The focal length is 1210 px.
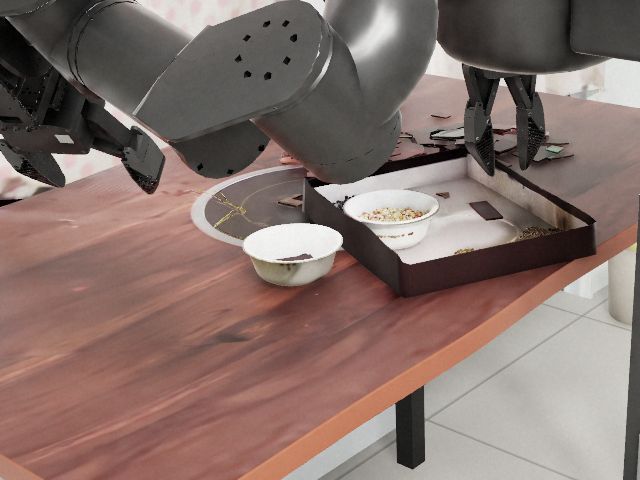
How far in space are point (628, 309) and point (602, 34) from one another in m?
1.889

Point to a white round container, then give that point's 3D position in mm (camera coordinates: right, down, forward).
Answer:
[265, 252], at (-61, 14, 1365)

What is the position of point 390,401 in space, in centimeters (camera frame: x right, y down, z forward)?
(6.5, 15.0, 112.7)

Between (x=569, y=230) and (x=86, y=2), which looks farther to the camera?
(x=569, y=230)

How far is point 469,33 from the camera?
106.8cm

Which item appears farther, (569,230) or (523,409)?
(523,409)

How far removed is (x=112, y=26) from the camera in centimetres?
87.3

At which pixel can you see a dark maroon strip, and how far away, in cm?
(476,206), 150.1 cm

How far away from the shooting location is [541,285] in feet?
4.280

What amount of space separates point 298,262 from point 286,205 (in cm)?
28.5

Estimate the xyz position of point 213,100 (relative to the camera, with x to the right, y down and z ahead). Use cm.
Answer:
(-6.5, -8.5, 74.2)

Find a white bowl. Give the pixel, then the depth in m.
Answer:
(374, 199), 1.444 m

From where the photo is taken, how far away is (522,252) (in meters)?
1.320

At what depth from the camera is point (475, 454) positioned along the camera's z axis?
7.713 ft

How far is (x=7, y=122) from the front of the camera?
3.360 feet

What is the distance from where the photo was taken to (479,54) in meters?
1.080

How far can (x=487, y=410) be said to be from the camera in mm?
2501

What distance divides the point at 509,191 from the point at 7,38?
0.756 metres

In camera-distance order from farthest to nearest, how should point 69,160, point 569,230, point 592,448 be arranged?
point 592,448
point 69,160
point 569,230

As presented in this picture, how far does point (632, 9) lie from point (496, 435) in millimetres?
1540
